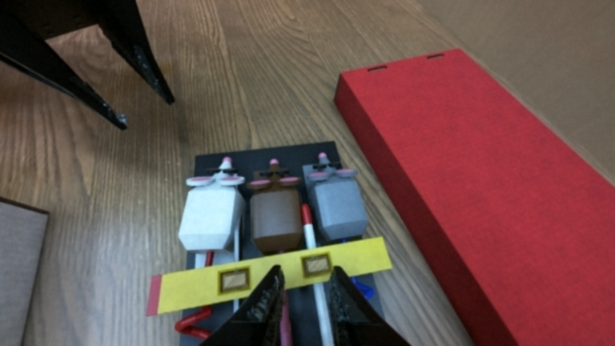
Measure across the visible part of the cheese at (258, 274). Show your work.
Real span ≈ 14.3 cm
Opposite edges: (149, 296), (386, 250)
Apparent span = √((386 - 149)² + (296 - 250)²) = 241 px
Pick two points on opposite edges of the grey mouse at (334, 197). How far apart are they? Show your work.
Real span ≈ 4.2 cm
Opposite edges: (310, 202), (360, 192)
Apparent span = √((360 - 310)² + (202 - 192)²) = 51 px
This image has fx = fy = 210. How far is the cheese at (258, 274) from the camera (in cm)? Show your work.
Depth = focal length · real span / apparent span = 210 · 14.3 / 241 = 12.5 cm
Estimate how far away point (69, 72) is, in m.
0.120
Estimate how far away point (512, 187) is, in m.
0.177
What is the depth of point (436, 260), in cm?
17.2
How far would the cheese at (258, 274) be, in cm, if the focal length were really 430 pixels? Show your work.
Depth = focal length · real span / apparent span = 430 · 14.3 / 241 = 25.5 cm
